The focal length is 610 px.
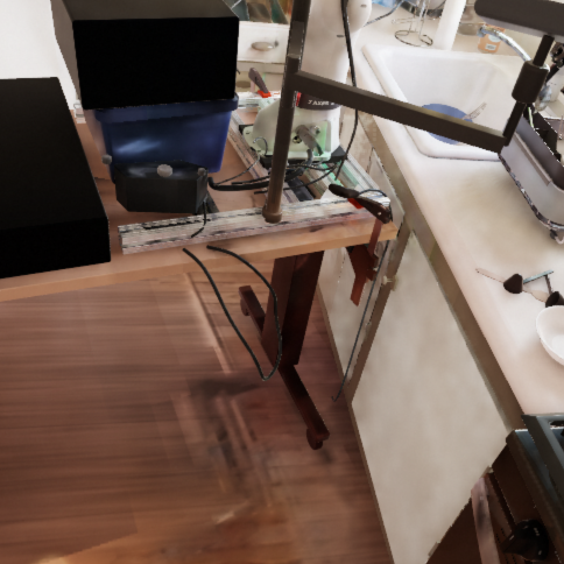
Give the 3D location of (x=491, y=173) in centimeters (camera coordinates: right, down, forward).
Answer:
(47.4, -24.6, 136.8)

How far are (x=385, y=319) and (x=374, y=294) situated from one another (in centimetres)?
10.3

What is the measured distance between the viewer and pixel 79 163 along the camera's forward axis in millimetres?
1135

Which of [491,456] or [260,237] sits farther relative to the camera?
[260,237]

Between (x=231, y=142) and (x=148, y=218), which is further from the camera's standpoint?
(x=231, y=142)

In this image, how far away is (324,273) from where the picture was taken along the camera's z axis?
82.98 inches

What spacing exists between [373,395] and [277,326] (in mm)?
495

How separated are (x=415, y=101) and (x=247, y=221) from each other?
981mm

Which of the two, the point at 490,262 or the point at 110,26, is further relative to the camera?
the point at 490,262

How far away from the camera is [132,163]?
1.147 metres

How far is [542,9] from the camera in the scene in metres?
0.609

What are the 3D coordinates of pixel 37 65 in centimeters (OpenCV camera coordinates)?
(-88.8, -78.7, 224.7)

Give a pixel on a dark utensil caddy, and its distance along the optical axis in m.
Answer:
[545,148], 1.158 m

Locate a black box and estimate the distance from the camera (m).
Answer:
[106, 6], 1.010 m

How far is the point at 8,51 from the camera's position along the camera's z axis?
7.219 feet

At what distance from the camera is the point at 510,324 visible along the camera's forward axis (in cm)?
100.0

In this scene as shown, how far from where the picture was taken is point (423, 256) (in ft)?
4.277

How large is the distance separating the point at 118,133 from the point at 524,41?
4.883ft

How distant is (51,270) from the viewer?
1.054 meters
